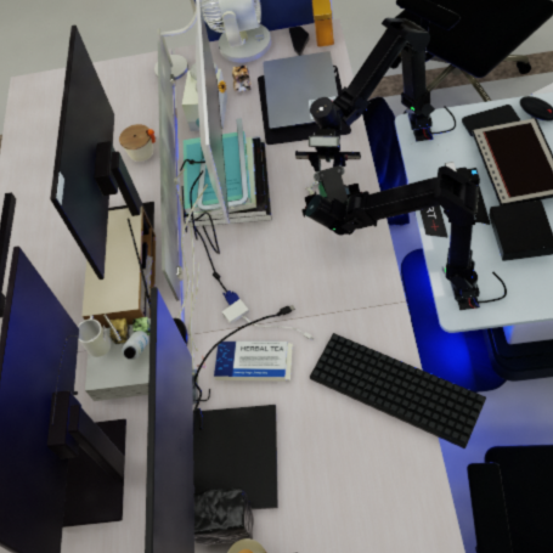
- What's nearer the camera in this picture, the white printed box at (238, 356) or the white fan at (246, 32)?
= white printed box
- I wonder if the black keyboard at (349, 376) is further away from the camera than the laptop at (283, 90). (yes/no)
= No
- For this photo, is the monitor at (208, 137) or the spot at (298, 185) closer to the camera?
= monitor at (208, 137)
- Which is nearer to us in this shot, the spot at (229, 520) or the spot at (361, 274)?
= spot at (229, 520)
